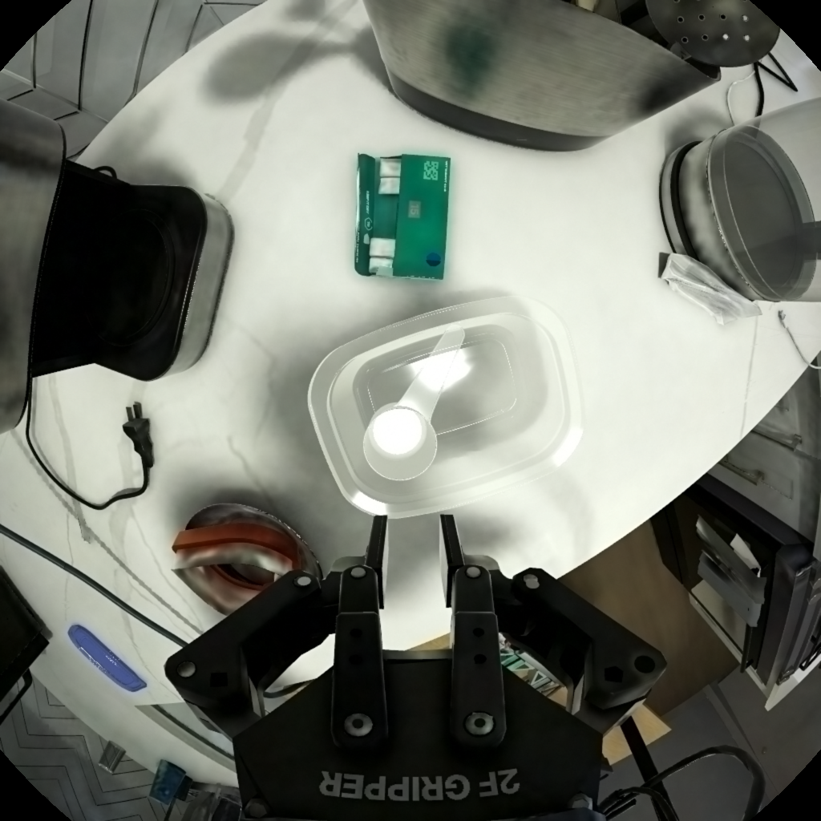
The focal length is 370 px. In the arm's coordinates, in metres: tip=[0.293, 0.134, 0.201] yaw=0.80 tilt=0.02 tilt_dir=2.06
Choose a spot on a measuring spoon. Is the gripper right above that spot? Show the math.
Measuring spoon: pixel (422, 395)
Spot straight below the gripper: (411, 444)
Gap right in the image ≈ 0.007 m
Gap up in the image ≈ 0.043 m
Image right, in the arm's axes = (cos(yaw), sin(yaw)) = (cos(0.80), sin(0.80)) = (0.697, 0.717)
Image up, in the arm's axes = (-sin(yaw), cos(yaw)) = (-0.717, 0.697)
Move = gap right · image right + gap up · image up = 0.007 · (0.697, 0.717) + 0.043 · (-0.717, 0.697) = (-0.026, 0.035) m
New position = tip + move = (0.293, 0.134) + (-0.026, 0.035) = (0.267, 0.169) m
Length of the move = √((-0.026)² + 0.035²) = 0.044 m
Lined up (within 0.02 m)? 0.044 ≥ 0.02, so no
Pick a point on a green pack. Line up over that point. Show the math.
Green pack: pixel (392, 231)
Spot straight below the gripper: (411, 444)
Gap right in the image ≈ -0.014 m
Gap up in the image ≈ 0.155 m
Image right, in the arm's axes = (cos(yaw), sin(yaw)) = (cos(0.80), sin(0.80)) = (0.697, 0.717)
Image up, in the arm's axes = (-sin(yaw), cos(yaw)) = (-0.717, 0.697)
Move = gap right · image right + gap up · image up = -0.014 · (0.697, 0.717) + 0.155 · (-0.717, 0.697) = (-0.121, 0.098) m
New position = tip + move = (0.293, 0.134) + (-0.121, 0.098) = (0.172, 0.232) m
Length of the move = √((-0.121)² + 0.098²) = 0.156 m
Lined up to begin with (within 0.02 m)? 0.156 ≥ 0.02, so no
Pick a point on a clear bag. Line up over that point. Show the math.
Clear bag: pixel (704, 289)
Spot straight below the gripper: (411, 444)
Gap right in the image ≈ 0.247 m
Gap up in the image ≈ 0.135 m
Image right, in the arm's axes = (cos(yaw), sin(yaw)) = (cos(0.80), sin(0.80)) = (0.697, 0.717)
Image up, in the arm's axes = (-sin(yaw), cos(yaw)) = (-0.717, 0.697)
Move = gap right · image right + gap up · image up = 0.247 · (0.697, 0.717) + 0.135 · (-0.717, 0.697) = (0.075, 0.271) m
New position = tip + move = (0.293, 0.134) + (0.075, 0.271) = (0.368, 0.405) m
Length of the move = √(0.075² + 0.271²) = 0.281 m
Lined up to begin with (within 0.02 m)? 0.281 ≥ 0.02, so no
